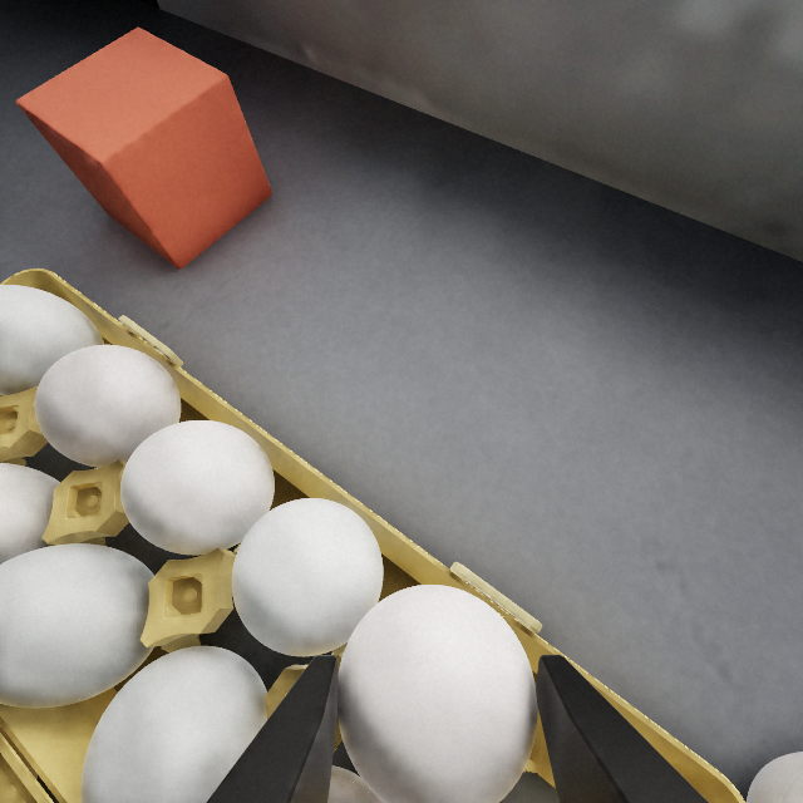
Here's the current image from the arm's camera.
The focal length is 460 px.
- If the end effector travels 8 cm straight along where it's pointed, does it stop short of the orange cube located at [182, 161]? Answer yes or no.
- yes
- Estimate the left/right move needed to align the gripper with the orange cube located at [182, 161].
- left: 9.3 cm
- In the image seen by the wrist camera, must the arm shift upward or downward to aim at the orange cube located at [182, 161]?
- up
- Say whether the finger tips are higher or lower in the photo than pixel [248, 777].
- higher
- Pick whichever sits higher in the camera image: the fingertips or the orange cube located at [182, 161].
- the orange cube located at [182, 161]
